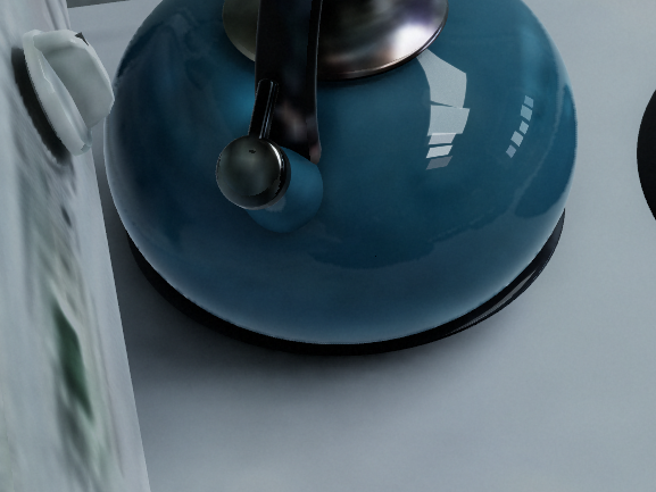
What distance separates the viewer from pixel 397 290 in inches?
49.60

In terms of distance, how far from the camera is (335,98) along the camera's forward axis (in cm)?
125.5

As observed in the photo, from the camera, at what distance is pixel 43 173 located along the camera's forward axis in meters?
1.12

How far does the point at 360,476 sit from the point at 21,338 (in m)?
0.29

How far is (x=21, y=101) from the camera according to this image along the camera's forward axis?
1134 millimetres

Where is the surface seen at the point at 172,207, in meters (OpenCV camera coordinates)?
(-0.063, -0.016, 1.270)

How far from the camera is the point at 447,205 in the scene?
1.25 metres

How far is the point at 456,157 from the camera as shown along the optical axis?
1.25 m

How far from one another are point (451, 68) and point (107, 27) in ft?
0.84

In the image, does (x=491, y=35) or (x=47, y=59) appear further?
(x=491, y=35)

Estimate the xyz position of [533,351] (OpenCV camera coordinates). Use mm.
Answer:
(85, 44, 1307)

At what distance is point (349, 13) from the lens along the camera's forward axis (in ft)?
4.17

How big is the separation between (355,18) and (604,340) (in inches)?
6.77

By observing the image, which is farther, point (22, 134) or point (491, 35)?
point (491, 35)

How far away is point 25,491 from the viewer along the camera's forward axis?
930 millimetres

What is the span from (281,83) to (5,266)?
23.0 centimetres

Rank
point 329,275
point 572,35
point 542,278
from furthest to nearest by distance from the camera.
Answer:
point 572,35, point 542,278, point 329,275
